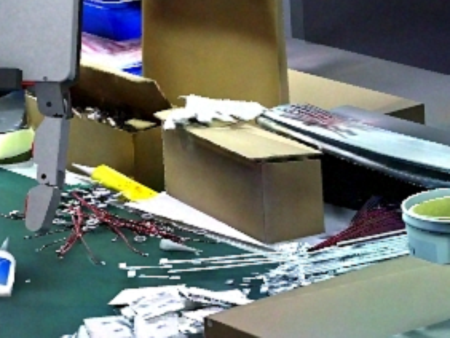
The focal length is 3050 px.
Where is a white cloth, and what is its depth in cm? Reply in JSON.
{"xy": [213, 117], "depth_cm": 342.4}
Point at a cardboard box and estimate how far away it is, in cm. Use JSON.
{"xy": [268, 192], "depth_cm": 329.5}
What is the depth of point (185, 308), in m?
3.087
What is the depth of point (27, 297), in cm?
320.7
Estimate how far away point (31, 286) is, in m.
3.243
